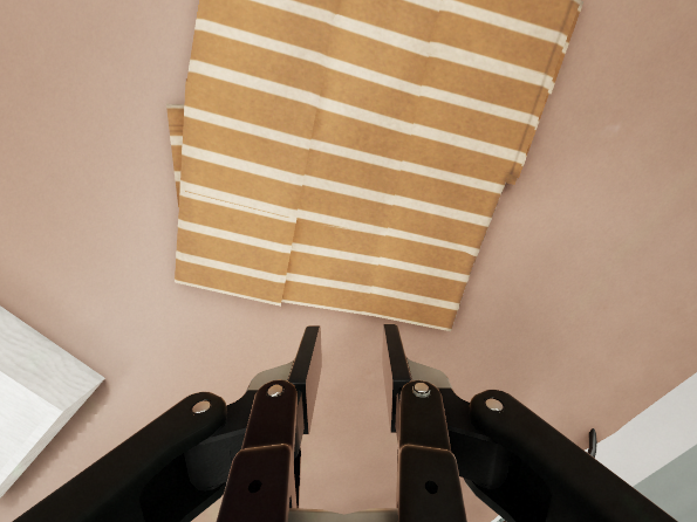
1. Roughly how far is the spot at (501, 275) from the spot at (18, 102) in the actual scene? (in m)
I get 0.408 m.
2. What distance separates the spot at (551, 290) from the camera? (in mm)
The spot at (551, 290) sits about 254 mm away.
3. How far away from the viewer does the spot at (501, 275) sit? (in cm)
It's 25.2 cm away.
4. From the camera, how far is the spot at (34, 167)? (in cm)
I'd estimate 24.6 cm.
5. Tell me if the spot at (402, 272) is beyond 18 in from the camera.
No.
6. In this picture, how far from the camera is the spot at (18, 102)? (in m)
Somewhere near 0.232 m.
